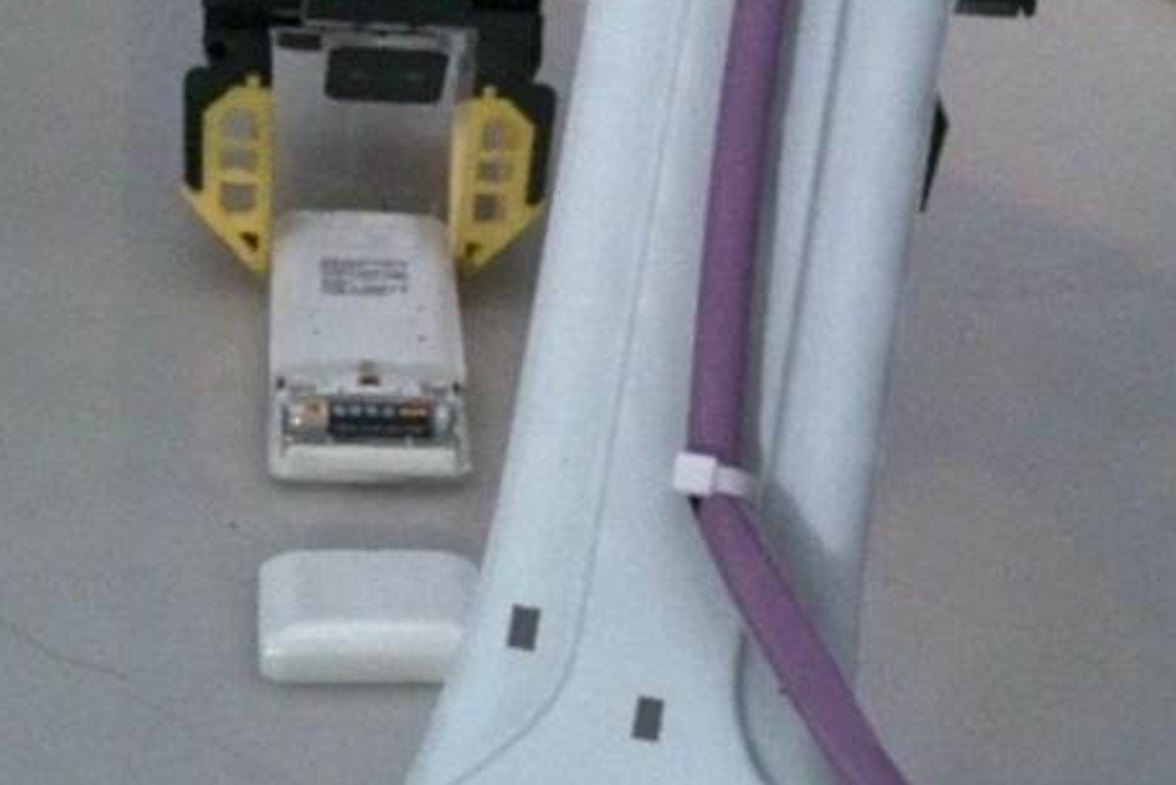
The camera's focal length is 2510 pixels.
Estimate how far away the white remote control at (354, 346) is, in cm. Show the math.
Real size: about 5.4 cm
Edge pixels: (270, 346), (462, 348)
Size in pixels = sqrt((462 - 270)^2 + (348 - 346)^2) = 192 px
Depth = focal length * real size / size in pixels = 2510 * 5.4 / 192 = 70.6 cm
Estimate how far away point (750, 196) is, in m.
0.308
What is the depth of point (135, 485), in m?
0.665
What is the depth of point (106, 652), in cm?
60.1
